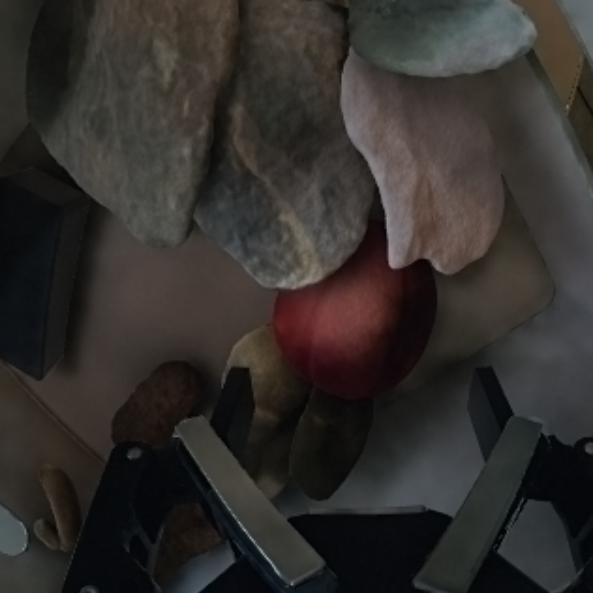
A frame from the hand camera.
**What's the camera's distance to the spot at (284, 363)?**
About 20.3cm

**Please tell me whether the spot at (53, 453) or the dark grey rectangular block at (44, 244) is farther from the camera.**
The spot at (53, 453)

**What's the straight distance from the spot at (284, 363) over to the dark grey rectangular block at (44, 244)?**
About 14.4cm

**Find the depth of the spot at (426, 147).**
About 12.3cm

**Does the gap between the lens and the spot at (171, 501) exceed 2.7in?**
Yes

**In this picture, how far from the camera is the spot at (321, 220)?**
About 14.1cm

